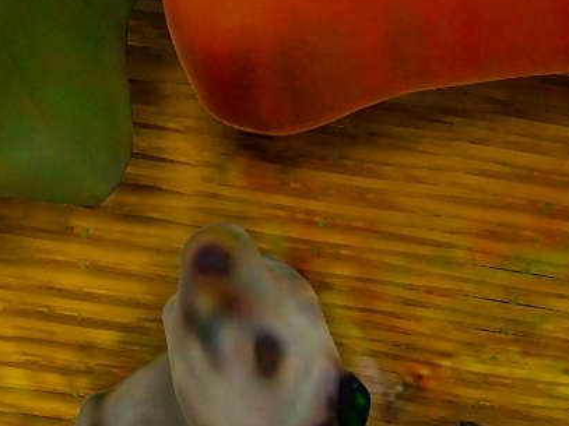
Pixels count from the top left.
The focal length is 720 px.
What's the distance to pixel 175,64 from the camera position (mm)? -> About 105 mm.
Estimate the camera's range to pixel 30,384. Measure in mm. -> About 127 mm.
Where along the depth axis is pixel 480,171, counting from the camera (mm)? -> About 115 mm.
Depth check: which is nearer the camera, pixel 229,9 or pixel 501,203? -> Pixel 229,9.
Is the camera more than 30 mm away from pixel 334,66? Write 1 for yes and 0 for no. -> 1
